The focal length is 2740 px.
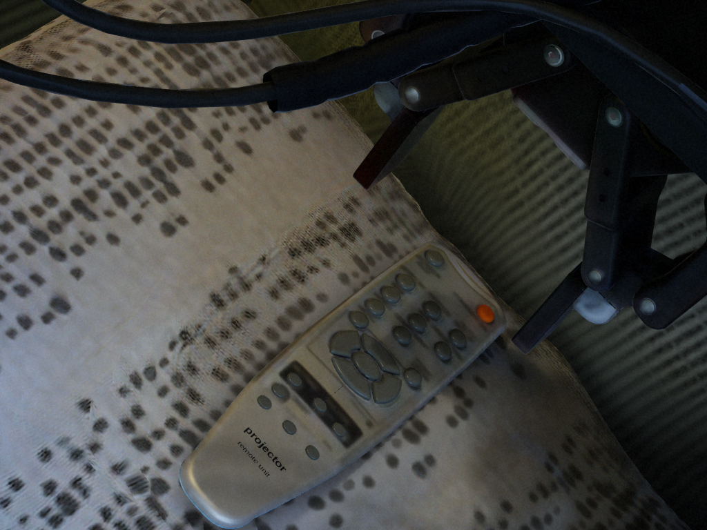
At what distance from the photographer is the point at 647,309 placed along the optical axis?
827 millimetres

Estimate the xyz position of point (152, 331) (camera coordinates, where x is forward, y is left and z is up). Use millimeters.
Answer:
(915, 67, -22)

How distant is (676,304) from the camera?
821mm

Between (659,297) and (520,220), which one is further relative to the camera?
(520,220)

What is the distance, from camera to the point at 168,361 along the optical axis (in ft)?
3.011

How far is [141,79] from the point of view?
978mm

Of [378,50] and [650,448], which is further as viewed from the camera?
[650,448]

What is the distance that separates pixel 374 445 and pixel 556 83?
16.4 cm

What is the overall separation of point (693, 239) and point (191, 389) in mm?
208

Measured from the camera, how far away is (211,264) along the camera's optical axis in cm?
94.3

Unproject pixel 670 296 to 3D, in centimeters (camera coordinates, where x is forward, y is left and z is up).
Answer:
(82.1, -9.5, -0.9)

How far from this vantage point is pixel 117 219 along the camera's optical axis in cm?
94.0

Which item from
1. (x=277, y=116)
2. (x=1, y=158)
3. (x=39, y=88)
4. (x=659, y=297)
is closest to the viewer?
(x=39, y=88)

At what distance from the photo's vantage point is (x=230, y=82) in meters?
0.999

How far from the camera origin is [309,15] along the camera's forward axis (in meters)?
0.665

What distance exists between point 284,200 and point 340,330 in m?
0.063

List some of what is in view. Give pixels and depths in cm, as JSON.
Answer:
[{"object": "silver remote", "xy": [252, 464], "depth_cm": 88.7}]

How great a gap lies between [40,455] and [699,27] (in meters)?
0.300
